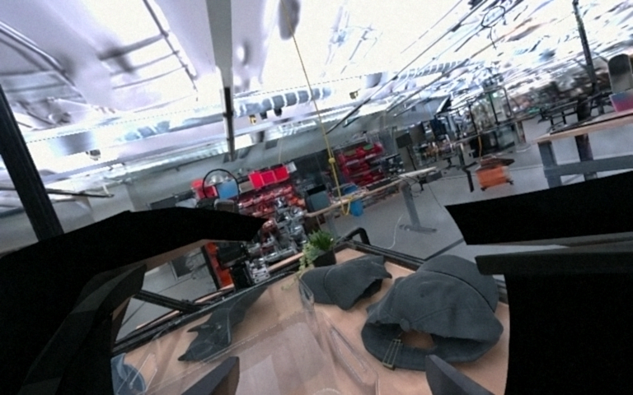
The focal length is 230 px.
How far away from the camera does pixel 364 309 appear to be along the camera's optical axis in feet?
1.42

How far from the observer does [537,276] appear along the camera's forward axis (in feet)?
0.04

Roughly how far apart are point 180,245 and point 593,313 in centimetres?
2.6

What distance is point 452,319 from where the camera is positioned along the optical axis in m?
0.28

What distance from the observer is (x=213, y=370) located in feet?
0.29

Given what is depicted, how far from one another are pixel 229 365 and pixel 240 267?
2.182ft

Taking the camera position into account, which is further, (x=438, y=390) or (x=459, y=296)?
(x=459, y=296)

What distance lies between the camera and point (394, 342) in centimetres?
31.5

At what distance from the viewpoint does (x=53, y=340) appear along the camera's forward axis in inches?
0.43

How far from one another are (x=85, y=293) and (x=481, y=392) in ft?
0.36

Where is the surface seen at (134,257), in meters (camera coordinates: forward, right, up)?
(0.016, -0.013, -0.004)

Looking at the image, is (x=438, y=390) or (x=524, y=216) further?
(x=438, y=390)

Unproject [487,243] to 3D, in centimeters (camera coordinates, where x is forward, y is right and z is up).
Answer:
(1.5, 1.1, -0.3)

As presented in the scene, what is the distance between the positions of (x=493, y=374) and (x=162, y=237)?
36.0cm

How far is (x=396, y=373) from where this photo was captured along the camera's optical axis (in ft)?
0.94

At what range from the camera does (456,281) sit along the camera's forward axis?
0.34 m

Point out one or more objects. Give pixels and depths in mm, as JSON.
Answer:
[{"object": "small green plant", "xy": [316, 254], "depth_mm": 645}]

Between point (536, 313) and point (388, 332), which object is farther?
point (388, 332)
